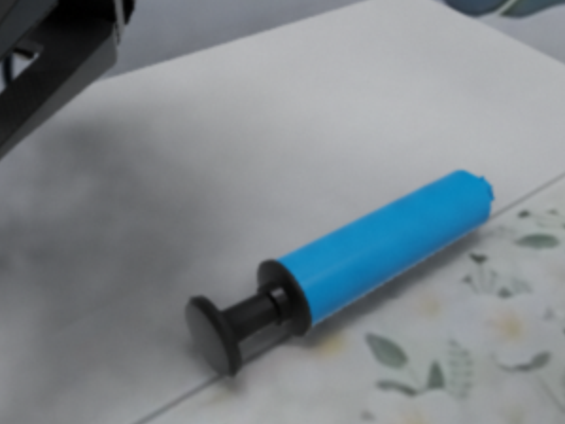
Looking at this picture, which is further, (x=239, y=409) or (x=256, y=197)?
(x=256, y=197)

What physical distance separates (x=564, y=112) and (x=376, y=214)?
0.187 metres

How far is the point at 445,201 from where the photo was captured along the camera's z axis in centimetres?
30.4

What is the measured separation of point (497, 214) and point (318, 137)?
112mm

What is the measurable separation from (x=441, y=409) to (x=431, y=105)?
0.219 metres

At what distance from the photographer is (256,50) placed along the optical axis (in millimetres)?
477

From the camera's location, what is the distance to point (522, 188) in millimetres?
357

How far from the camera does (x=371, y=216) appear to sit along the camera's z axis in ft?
0.971

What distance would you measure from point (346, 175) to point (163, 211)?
9.4 centimetres

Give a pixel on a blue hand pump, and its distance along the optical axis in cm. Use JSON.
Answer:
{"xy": [329, 277], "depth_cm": 27.2}

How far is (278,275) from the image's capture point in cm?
27.0

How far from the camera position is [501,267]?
31.2 centimetres

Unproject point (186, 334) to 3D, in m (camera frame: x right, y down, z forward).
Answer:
(-0.038, 0.049, 0.290)

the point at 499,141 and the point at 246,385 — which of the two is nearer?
the point at 246,385

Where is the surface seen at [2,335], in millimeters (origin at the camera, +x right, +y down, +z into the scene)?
(-109, 49, 293)

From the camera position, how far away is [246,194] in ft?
1.178

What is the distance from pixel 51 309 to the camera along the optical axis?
0.995ft
